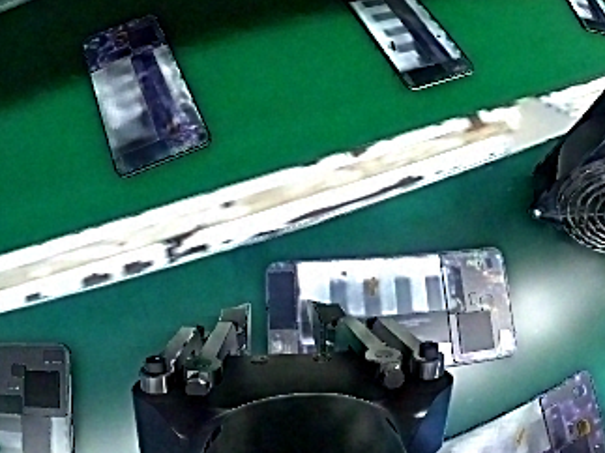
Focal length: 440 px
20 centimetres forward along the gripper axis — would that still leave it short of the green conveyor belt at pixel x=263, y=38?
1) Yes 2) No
2
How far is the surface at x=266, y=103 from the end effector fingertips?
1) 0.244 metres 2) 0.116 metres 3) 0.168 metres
3
